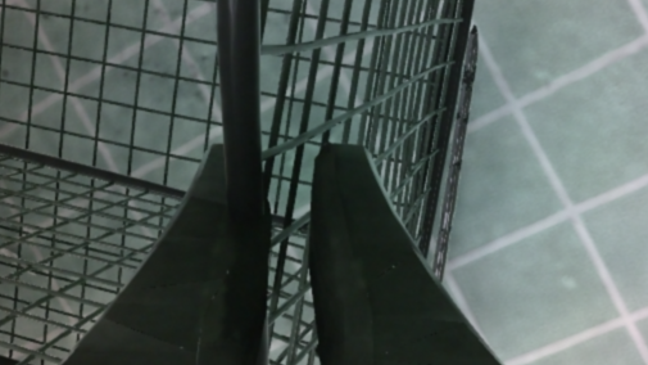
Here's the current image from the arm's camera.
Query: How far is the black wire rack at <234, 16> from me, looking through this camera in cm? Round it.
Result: 9 centimetres
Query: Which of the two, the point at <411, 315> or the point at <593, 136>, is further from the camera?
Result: the point at <593, 136>
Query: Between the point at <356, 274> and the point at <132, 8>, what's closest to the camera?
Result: the point at <356, 274>
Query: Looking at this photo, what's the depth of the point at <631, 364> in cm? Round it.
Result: 32 centimetres
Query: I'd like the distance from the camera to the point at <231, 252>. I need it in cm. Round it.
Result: 10 centimetres
